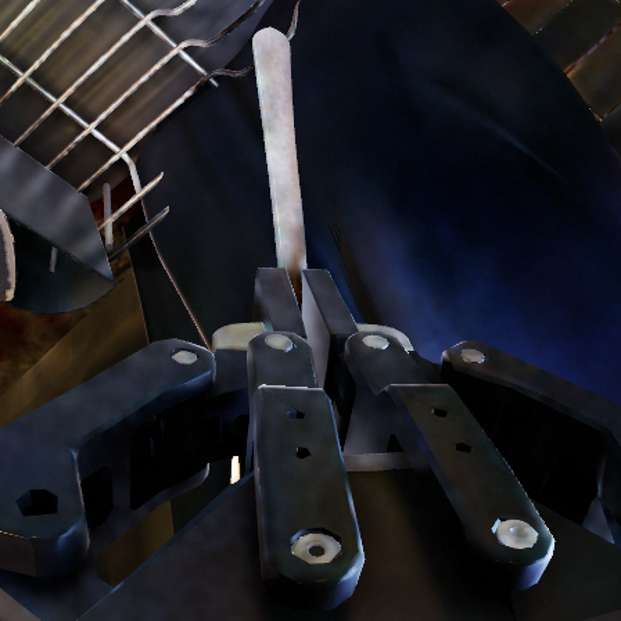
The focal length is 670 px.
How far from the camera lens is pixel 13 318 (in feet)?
2.023

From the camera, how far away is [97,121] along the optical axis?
0.431m

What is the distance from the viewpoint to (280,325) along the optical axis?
0.139 metres

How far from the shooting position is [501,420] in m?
0.131

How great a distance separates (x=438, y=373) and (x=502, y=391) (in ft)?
0.050

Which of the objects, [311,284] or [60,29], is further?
[60,29]

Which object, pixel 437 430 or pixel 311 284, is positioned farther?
pixel 311 284

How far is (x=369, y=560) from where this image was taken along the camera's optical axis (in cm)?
8.4

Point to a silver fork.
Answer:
(282, 172)

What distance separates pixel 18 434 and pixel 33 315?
1.899 feet

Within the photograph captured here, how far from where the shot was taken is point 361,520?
91 millimetres

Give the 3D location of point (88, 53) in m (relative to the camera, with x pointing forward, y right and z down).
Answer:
(0.413, -0.147, -0.176)

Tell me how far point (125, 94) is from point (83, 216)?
91mm

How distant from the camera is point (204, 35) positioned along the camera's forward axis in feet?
1.417

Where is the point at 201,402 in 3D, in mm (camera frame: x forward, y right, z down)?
(116, -19, 16)

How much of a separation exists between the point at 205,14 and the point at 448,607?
16.79 inches

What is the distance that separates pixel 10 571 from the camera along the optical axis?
0.255 ft
